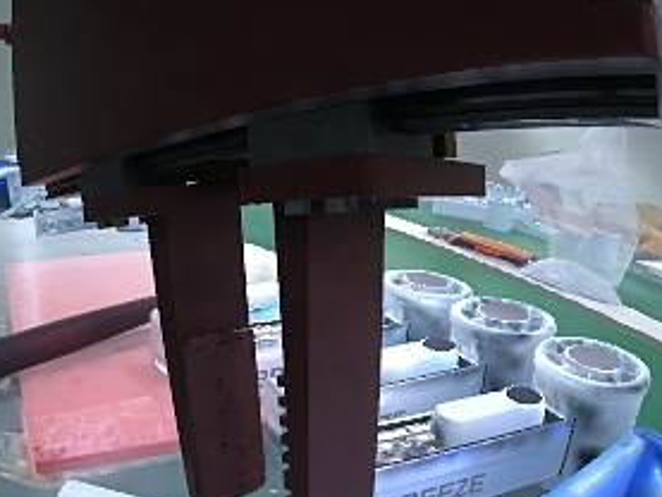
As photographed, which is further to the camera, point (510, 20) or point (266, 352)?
point (266, 352)

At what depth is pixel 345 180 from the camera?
0.075 m

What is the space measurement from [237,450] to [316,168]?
8.3 centimetres

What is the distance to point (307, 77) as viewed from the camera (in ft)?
0.242

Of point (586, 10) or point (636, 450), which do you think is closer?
point (586, 10)

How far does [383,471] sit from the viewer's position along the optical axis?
17.4 cm

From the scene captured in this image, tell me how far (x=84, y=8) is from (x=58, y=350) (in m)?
0.211

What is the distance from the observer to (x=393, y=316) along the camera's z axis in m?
0.306

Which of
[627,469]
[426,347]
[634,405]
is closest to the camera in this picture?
[627,469]

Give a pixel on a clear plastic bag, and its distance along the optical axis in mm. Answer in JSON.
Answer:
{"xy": [596, 192], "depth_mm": 604}

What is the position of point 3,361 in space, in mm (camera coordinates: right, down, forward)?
(-165, 51, 241)

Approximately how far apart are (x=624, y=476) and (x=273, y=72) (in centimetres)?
19.0

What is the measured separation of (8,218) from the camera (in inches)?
27.97

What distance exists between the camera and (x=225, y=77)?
0.084 m

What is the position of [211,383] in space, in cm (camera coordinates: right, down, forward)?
(-2.8, 3.1, 12.4)

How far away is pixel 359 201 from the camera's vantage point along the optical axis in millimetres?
98

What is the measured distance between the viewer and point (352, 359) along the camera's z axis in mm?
103
